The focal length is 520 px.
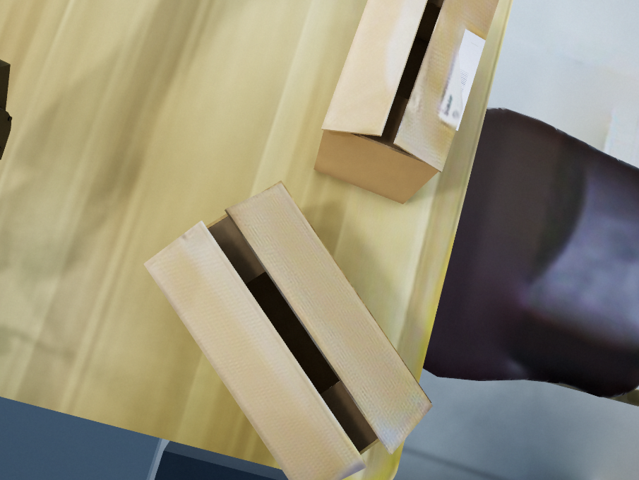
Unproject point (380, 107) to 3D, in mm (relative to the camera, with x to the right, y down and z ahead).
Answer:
(44, -95, 374)

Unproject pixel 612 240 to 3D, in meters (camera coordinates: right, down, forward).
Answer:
(0.482, 0.001, 0.852)

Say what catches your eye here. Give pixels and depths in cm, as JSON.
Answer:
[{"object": "open brown box", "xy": [324, 382], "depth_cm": 48.0}]

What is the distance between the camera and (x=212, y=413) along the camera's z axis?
46.8 cm

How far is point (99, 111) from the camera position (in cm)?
48.8

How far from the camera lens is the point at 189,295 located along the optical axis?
0.345 meters

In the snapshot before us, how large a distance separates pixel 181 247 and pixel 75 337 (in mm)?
192

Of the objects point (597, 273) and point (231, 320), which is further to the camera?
point (597, 273)

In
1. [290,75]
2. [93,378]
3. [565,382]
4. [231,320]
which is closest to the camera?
[231,320]

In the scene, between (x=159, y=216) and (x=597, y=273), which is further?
(x=597, y=273)

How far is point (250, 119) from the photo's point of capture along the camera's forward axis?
504 mm

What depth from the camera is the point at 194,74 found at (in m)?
0.503

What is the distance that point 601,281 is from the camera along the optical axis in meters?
0.840

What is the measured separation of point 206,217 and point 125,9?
0.216 metres

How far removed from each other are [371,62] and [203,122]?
7.37 inches

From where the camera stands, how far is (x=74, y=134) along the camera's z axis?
19.03 inches

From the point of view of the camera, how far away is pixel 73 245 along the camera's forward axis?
471mm

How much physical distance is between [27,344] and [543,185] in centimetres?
75.4
